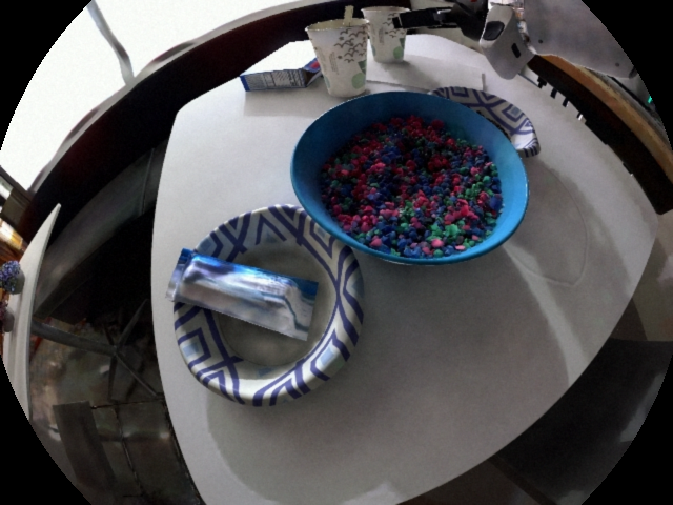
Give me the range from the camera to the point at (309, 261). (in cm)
19.6cm.

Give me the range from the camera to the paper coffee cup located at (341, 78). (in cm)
28.1cm.

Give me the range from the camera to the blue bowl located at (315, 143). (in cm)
18.6cm.

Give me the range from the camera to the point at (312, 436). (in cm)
13.8cm.

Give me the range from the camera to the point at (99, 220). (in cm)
73.1cm.

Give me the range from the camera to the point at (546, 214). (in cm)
18.5cm.

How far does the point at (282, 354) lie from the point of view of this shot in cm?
16.7cm.

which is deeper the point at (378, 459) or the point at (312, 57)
The point at (312, 57).

